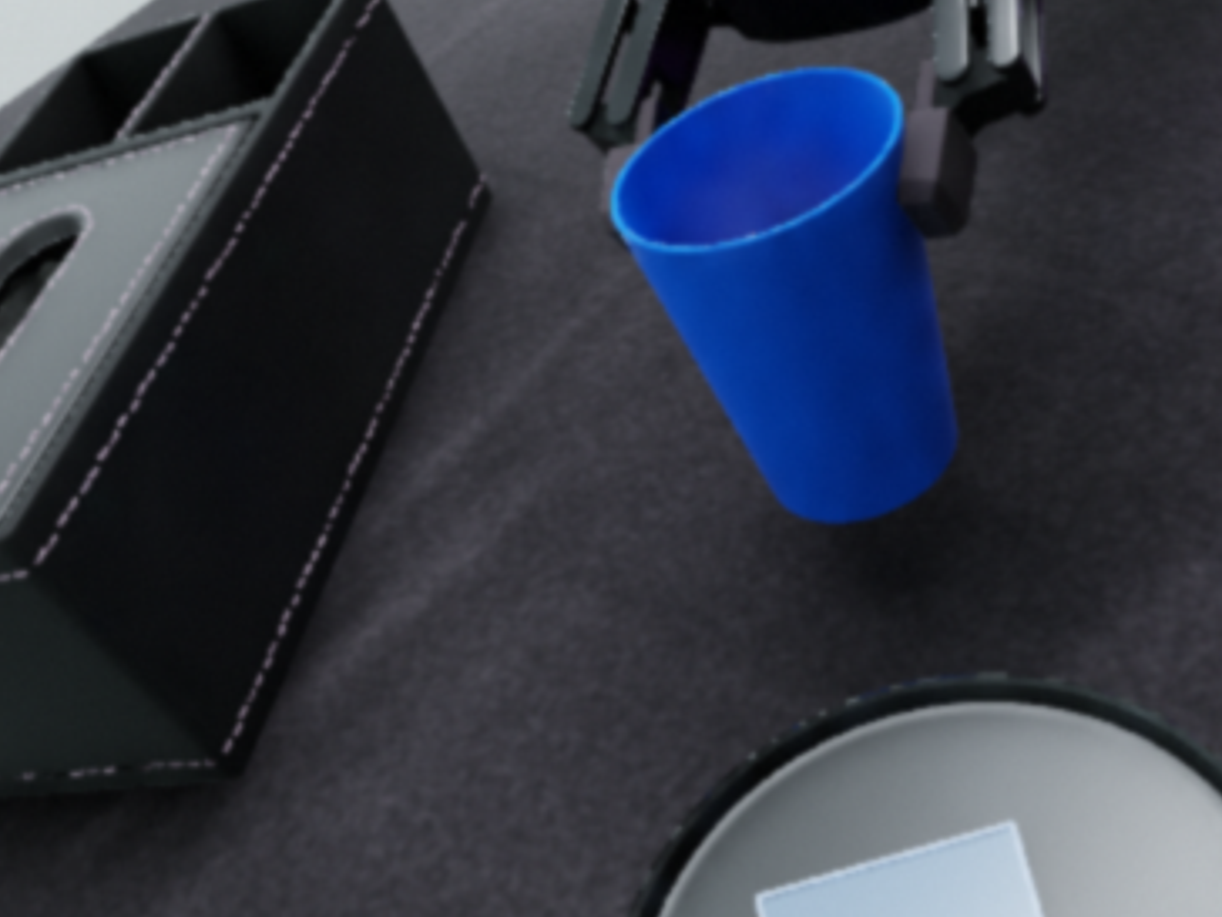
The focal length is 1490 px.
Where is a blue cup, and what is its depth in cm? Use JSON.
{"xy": [787, 172], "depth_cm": 32.6}
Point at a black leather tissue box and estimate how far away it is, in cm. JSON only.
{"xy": [219, 475], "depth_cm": 39.7}
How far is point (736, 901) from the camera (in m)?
0.19
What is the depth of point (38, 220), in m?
0.44
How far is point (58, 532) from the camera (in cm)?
34.3
